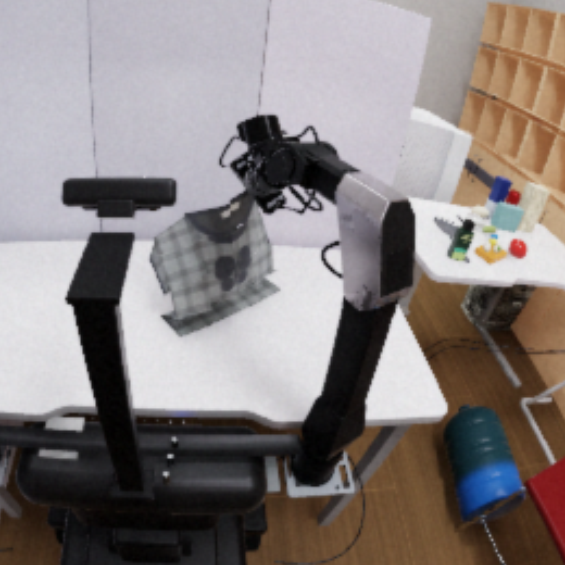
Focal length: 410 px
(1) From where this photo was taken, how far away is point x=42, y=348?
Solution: 71.6 centimeters.
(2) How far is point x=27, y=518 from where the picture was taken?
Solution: 98.9 centimeters.
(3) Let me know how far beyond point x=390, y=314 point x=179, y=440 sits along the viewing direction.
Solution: 9.6 centimeters.
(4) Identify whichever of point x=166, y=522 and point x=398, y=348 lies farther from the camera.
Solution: Point x=398, y=348.
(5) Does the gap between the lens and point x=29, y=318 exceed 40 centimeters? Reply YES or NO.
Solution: YES.
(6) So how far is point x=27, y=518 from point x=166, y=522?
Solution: 75.6 centimeters.
